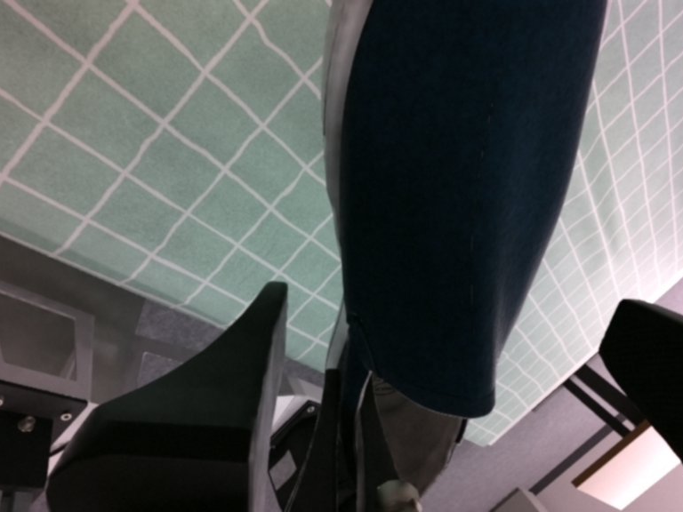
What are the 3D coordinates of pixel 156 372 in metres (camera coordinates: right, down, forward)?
(-0.628, 0.392, 1.311)

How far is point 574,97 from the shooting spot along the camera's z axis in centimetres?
12.2

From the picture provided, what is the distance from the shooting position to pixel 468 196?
0.115 metres

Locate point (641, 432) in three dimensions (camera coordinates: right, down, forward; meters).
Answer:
(1.140, 0.676, 1.625)

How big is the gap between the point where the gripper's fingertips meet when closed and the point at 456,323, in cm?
0.4

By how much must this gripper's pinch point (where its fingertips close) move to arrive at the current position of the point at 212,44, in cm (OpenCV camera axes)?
(-10.7, -13.8, 9.9)

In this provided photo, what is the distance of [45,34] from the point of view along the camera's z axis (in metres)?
0.186

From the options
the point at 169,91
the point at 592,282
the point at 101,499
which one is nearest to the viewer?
the point at 101,499

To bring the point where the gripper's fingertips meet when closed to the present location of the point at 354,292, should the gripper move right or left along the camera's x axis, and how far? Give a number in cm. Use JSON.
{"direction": "left", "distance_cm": 2.8}

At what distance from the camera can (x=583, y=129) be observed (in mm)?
409

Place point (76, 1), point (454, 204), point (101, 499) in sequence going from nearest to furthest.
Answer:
1. point (101, 499)
2. point (454, 204)
3. point (76, 1)

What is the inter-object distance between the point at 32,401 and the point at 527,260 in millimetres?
347

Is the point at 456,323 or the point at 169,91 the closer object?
the point at 456,323

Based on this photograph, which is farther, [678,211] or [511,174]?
[678,211]

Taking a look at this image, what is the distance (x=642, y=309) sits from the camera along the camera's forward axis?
118 millimetres

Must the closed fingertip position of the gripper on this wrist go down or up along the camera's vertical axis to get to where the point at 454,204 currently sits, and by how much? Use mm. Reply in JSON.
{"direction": "up", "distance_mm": 32}

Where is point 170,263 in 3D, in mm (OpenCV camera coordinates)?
(-124, 6, 281)

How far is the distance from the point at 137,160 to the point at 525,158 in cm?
21.4

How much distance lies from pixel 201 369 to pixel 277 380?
3.6 centimetres

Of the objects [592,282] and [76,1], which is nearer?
[76,1]

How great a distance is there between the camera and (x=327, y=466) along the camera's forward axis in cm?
16.2

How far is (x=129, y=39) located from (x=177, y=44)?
0.024 meters

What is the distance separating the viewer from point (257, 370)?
6.7cm

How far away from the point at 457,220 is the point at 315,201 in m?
0.207

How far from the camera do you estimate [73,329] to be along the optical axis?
456 millimetres

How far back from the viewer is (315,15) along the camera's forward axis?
0.242m

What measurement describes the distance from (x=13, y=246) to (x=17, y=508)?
0.329 meters
